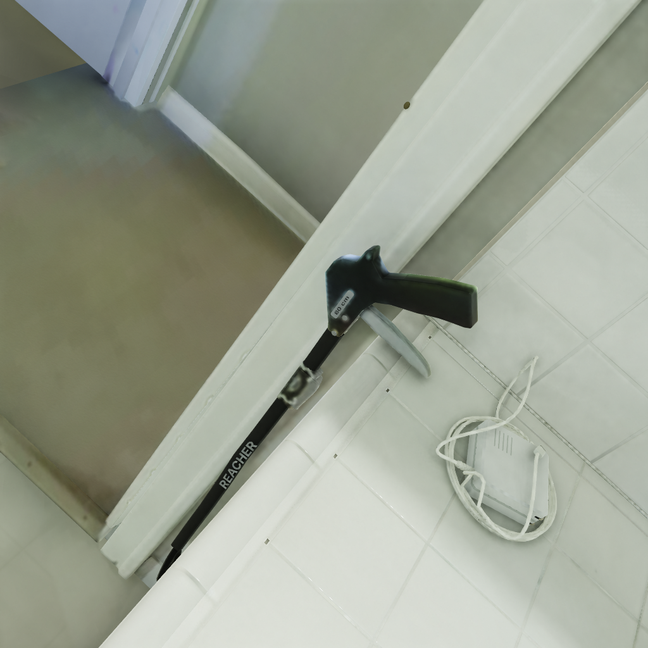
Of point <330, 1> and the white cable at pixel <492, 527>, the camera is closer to the white cable at pixel <492, 527>.
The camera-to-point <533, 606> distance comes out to 69.1 cm.
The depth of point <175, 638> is 51.7 cm.
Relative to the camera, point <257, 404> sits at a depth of 104.9 cm.
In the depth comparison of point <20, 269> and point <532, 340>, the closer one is point <532, 340>.
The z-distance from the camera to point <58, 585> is 139.0 cm.
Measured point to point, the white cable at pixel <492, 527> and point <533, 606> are 7.6 cm apart.
